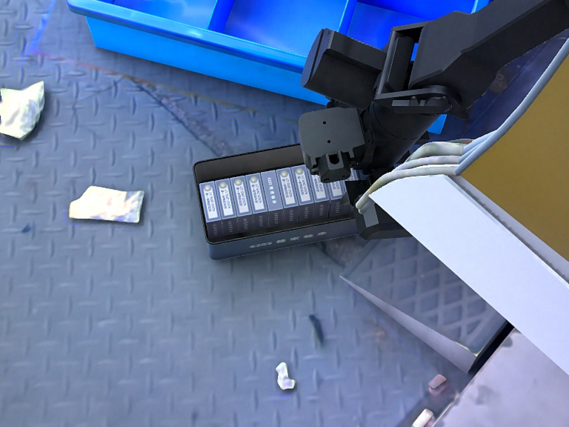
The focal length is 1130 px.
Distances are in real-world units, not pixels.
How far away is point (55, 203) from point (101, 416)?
24.2 cm

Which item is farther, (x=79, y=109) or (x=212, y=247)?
(x=79, y=109)

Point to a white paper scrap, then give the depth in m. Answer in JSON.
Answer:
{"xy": [124, 205], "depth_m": 1.217}

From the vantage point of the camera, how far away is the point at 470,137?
1245 mm

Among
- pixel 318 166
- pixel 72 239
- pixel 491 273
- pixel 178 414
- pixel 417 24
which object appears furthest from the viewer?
pixel 72 239

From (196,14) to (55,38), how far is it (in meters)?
0.165

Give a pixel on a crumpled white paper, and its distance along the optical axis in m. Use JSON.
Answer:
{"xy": [18, 121], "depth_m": 1.241}

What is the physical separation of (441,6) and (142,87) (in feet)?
1.152

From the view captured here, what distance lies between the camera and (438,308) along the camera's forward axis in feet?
3.688

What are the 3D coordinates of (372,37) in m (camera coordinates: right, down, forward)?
(0.101, -0.203, 1.298)

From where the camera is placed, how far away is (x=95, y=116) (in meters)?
1.263

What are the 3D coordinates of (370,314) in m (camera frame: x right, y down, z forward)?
(0.089, 0.105, 1.172)

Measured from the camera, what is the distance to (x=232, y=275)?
3.902ft

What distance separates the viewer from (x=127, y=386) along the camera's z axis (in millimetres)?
1142

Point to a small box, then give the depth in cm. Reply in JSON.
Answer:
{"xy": [298, 176], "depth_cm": 118.0}

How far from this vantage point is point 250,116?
1.263 m

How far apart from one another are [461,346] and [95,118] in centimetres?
48.2

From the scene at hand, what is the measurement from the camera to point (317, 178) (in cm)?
118.0

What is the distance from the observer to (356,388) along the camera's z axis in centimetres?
114.0
